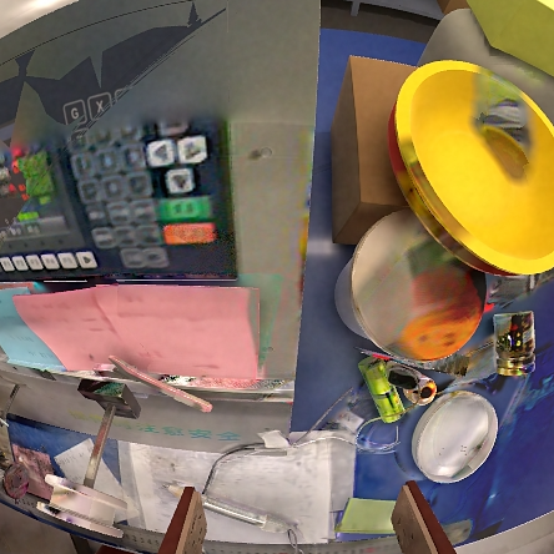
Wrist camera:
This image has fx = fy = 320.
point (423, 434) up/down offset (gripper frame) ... 9.9 cm down.
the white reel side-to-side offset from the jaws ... 10.8 cm to the left.
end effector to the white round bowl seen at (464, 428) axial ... 16.4 cm.
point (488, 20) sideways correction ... 16.4 cm to the right.
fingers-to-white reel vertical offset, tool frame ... 1.9 cm down.
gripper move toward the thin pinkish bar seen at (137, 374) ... 8.9 cm to the left / 2.3 cm up / 7.0 cm forward.
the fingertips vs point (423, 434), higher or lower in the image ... Lower.
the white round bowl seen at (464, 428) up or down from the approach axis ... Down.
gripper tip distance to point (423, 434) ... 23.9 cm.
